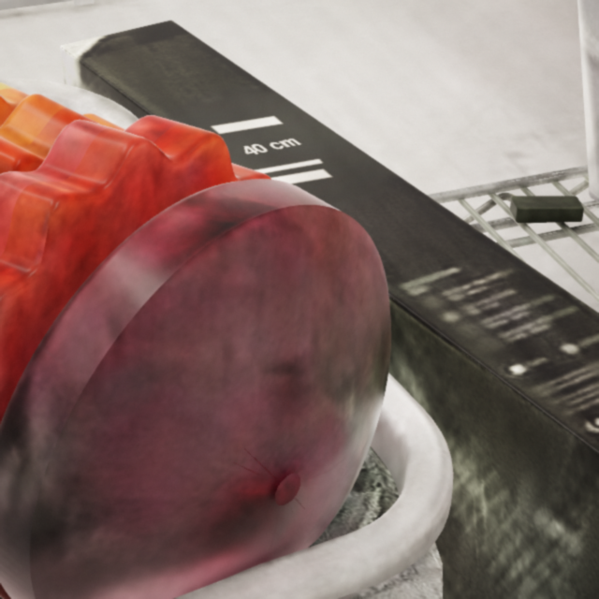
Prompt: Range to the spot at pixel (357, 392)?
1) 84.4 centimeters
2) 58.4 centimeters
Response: 2

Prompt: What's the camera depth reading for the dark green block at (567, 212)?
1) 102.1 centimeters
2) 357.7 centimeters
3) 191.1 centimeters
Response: 1

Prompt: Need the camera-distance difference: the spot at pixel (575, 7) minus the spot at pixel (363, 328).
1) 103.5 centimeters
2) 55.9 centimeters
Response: 1

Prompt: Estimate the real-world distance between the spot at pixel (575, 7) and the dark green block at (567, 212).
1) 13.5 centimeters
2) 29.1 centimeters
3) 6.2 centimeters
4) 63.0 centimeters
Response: 4

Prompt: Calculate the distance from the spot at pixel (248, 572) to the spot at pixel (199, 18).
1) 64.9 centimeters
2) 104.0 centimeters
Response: 2

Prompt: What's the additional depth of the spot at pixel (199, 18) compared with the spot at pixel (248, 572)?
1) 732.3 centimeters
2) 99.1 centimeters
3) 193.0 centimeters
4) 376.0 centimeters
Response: 2

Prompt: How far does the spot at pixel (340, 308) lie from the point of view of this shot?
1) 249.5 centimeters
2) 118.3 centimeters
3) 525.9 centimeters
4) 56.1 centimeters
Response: 4

